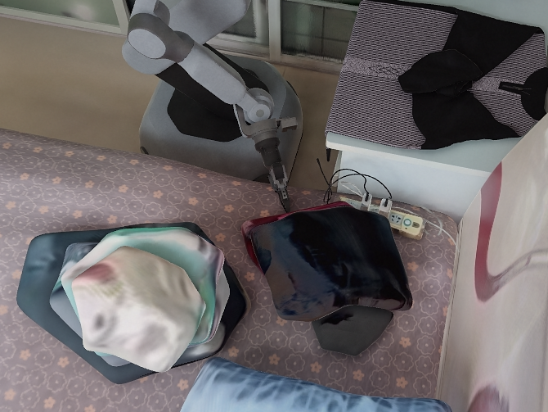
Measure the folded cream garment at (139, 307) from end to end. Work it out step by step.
Real size ≈ 27.9 cm
Opposite edges: (72, 286), (198, 326)
Apparent size = √((198 - 72)² + (326 - 286)²) = 132 px
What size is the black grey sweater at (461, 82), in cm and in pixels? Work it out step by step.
Real size ≈ 50.7 cm
Opposite edges: (342, 65), (545, 94)
Apparent size = √((545 - 342)² + (94 - 65)²) = 205 px
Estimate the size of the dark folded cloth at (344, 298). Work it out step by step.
Real size ≈ 35.9 cm
Opposite edges: (312, 210), (364, 351)
Apparent size = √((364 - 312)² + (351 - 210)²) = 150 px
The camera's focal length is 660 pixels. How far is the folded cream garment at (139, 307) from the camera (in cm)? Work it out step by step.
Depth = focal length · real size / apparent size = 660 · 27.9 / 132 = 139.5 cm
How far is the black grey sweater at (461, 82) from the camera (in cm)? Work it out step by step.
Depth = focal length · real size / apparent size = 660 · 50.7 / 205 = 163.2 cm
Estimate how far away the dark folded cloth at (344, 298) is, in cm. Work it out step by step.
Depth = focal length · real size / apparent size = 660 · 35.9 / 150 = 158.0 cm
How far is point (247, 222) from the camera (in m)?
1.68
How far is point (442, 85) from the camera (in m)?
1.64
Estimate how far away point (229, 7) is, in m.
1.70
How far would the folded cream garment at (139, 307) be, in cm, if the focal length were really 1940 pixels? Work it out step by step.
Depth = focal length · real size / apparent size = 1940 · 27.9 / 132 = 410.0 cm
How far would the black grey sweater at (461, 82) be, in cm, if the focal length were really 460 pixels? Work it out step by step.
Depth = focal length · real size / apparent size = 460 · 50.7 / 205 = 113.8 cm
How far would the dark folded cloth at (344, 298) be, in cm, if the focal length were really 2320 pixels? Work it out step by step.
Depth = focal length · real size / apparent size = 2320 · 35.9 / 150 = 555.3 cm
